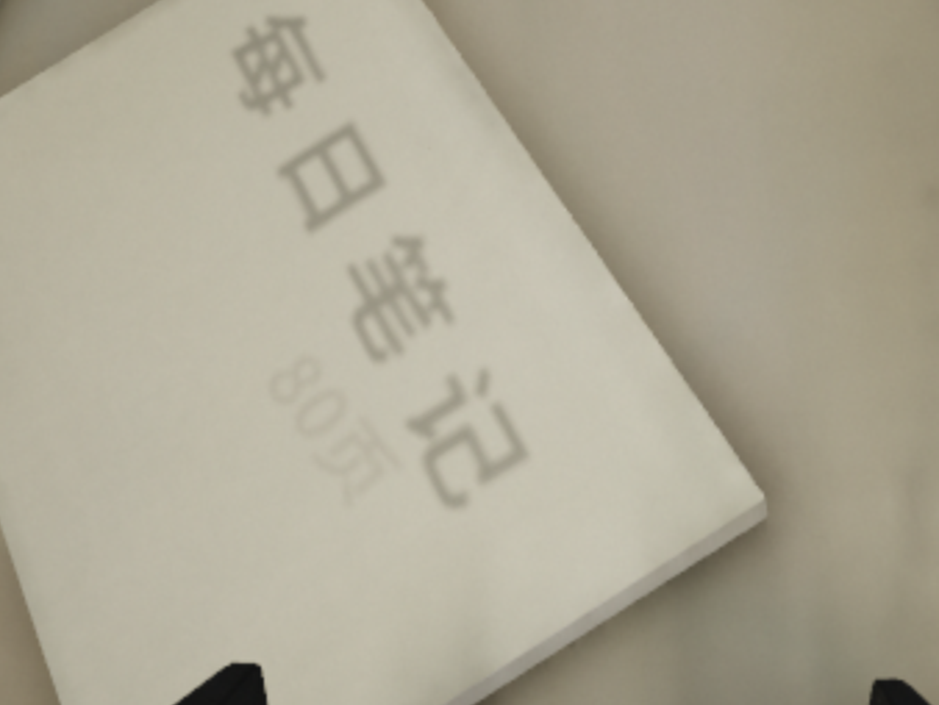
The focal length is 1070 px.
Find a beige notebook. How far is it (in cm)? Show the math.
Position in the image: (265, 331)
Edge pixels: (8, 544), (558, 195)
Span in the image = √((558 - 8)² + (544 - 195)²) = 651 px
True span ≈ 13.8 cm
Distance from the camera = focal length · true span / span in the image = 1070 · 13.8 / 651 = 22.7 cm
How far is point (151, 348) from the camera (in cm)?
23.7
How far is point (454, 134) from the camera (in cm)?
24.2
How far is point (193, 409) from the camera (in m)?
0.230
